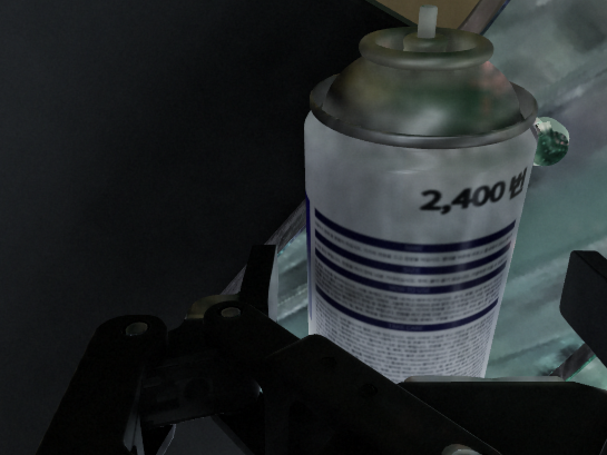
Operator: Tell me the distance from the camera to pixel 172,95. I need it in cm.
Robot: 19.0 centimeters
Operator: From where this photo was taken, how far away is pixel 54,347? I need it in cm.
Robot: 25.8 centimeters
Operator: Depth reading at pixel 238,7? I need it in cm.
Robot: 17.3 centimeters
Operator: Depth of pixel 240,338 from the viewer? I need it in cm.
Robot: 10.2 centimeters
Operator: How far does pixel 319,170 lie from the point of view of this shot? I need it in cm.
Robot: 13.0 centimeters
Operator: For this image, determine the depth of pixel 404,144. I need it in cm.
Robot: 11.2 centimeters
